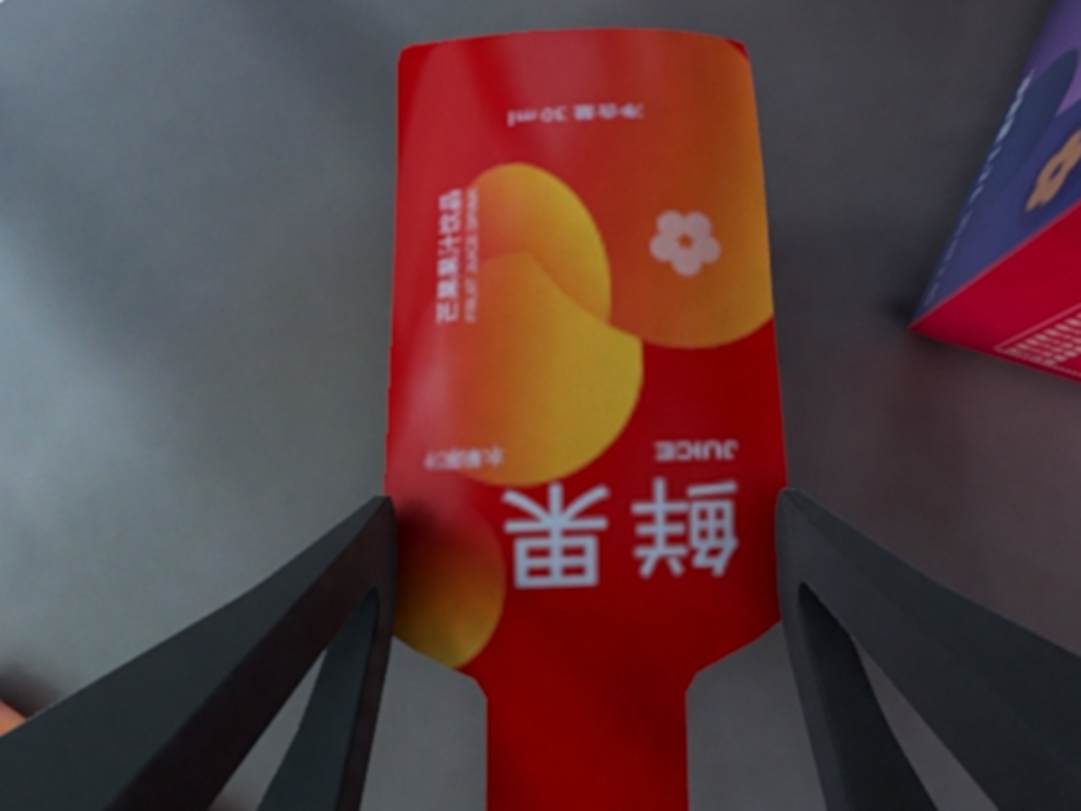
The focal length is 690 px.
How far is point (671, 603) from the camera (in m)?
0.11
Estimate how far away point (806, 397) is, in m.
0.17
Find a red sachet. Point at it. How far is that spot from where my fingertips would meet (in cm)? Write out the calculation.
Where the fingertips would meet: at (584, 521), depth ≈ 11.6 cm
Red sachet: at (646, 308), depth ≈ 11.6 cm
Forward = object depth − fingertip depth = 11.6 − 11.6 = 0.0 cm
Right of the fingertips ≈ 1.0 cm
Down from the fingertips ≈ -3.5 cm
Total distance = √(forward² + right² + down²) = √(0.0² + 1.0² + (-3.5)²) = 3.6 cm
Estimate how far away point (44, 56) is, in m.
0.20
